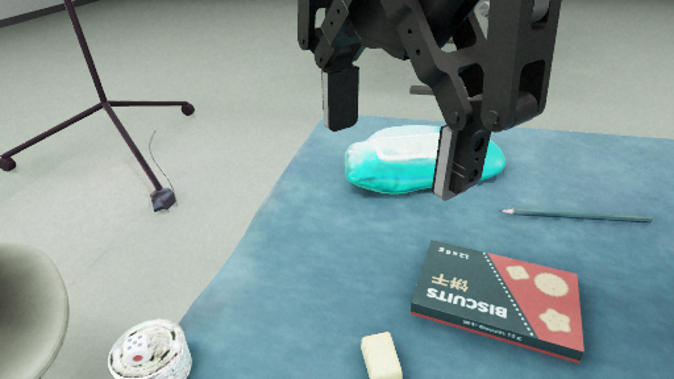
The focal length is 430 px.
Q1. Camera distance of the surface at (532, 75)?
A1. Its depth is about 6.5 inches.

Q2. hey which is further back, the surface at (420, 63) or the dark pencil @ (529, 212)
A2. The dark pencil @ (529, 212) is more distant.

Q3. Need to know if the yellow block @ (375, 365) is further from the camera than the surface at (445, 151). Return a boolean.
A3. true

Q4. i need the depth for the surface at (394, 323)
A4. 16.0 inches from the camera.

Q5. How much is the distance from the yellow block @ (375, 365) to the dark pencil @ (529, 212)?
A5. 11.7 inches or so.

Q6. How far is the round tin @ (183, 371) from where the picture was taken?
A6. Around 14.2 inches.

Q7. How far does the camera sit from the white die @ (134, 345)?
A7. Around 13.2 inches.

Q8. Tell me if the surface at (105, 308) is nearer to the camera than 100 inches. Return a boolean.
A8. true

